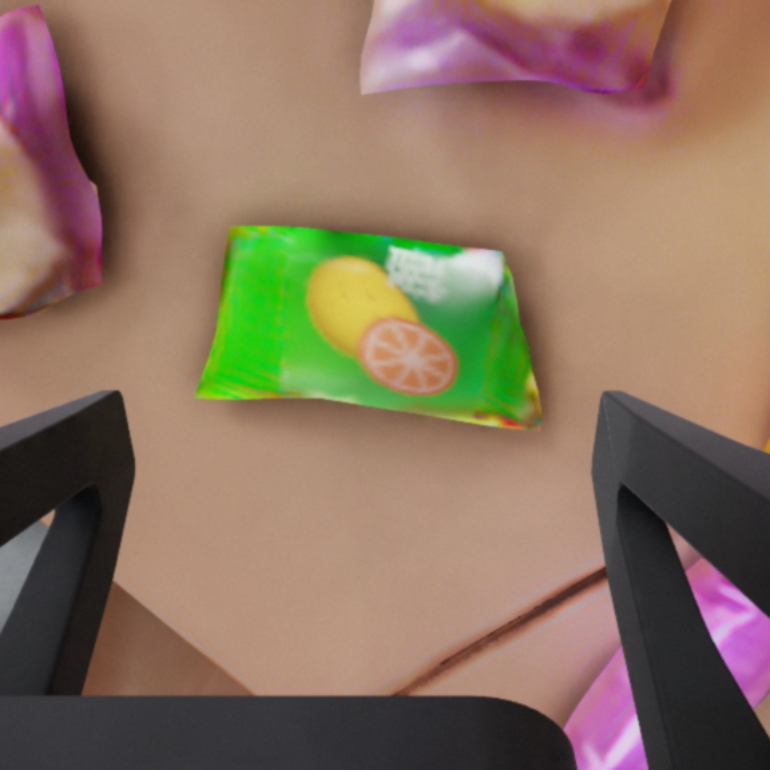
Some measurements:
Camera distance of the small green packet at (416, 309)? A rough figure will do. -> 16 cm
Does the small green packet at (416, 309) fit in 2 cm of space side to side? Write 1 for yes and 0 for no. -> 0
